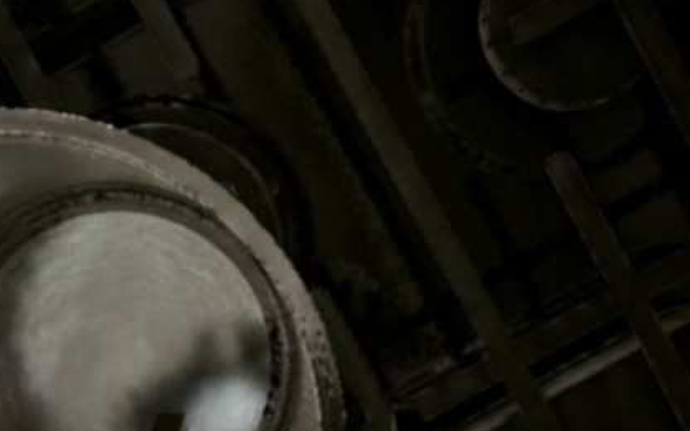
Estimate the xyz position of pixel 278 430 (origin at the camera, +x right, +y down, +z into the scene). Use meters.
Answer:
(-0.024, 0.077, 0.209)

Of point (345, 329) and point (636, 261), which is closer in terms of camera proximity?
point (345, 329)

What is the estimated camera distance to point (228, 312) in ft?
0.69

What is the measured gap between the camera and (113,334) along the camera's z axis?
20.8 centimetres

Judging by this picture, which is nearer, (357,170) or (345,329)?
(345,329)

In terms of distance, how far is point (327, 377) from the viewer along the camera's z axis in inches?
5.32

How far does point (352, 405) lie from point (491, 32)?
17.7 cm

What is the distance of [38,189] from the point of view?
0.634 feet

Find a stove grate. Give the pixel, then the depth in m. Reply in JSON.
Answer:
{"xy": [667, 70], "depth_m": 0.222}

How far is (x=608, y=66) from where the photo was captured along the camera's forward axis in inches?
10.01

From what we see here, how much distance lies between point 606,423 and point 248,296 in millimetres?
164

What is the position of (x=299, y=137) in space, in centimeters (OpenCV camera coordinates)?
(-2.1, -3.6, 27.5)

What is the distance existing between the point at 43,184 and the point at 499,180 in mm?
193

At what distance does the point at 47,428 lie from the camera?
0.21 metres

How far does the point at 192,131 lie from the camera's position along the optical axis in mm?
252

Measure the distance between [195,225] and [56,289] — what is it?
0.06 m

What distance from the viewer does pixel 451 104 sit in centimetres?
27.4

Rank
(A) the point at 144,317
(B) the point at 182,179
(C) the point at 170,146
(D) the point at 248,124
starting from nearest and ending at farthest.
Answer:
(B) the point at 182,179 < (A) the point at 144,317 < (C) the point at 170,146 < (D) the point at 248,124
